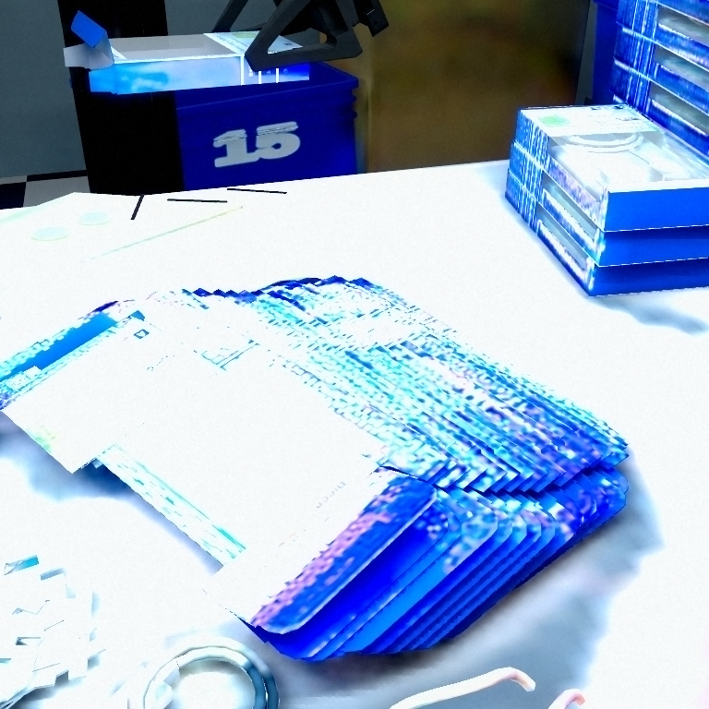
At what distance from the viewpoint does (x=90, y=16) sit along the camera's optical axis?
32.97 inches

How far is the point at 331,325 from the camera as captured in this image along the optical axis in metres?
0.387

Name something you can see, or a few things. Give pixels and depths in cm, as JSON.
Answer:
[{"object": "white coil", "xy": [162, 672], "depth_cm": 24.9}, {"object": "flat blue carton", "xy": [466, 545], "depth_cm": 26.5}, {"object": "pale sheet", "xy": [15, 253], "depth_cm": 49.8}]

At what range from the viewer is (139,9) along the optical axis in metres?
0.847

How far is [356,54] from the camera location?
0.611 m

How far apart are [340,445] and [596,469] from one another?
10.2 centimetres

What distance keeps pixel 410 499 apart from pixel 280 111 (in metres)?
1.659

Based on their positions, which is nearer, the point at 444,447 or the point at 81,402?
the point at 444,447

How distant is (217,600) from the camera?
10.10 inches

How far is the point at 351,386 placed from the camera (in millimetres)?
330

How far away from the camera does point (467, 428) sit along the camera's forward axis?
1.042 feet

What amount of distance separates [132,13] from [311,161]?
3.519 ft

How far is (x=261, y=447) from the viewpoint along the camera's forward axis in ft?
1.002

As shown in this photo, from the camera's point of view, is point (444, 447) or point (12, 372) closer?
point (444, 447)

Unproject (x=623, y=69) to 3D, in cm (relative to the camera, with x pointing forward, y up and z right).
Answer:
(54.3, 18.1, 17.1)

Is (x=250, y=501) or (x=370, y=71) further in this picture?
(x=370, y=71)

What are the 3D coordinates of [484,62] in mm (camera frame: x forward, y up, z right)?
(1865, 638, 283)

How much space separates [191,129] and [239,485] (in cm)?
156.2
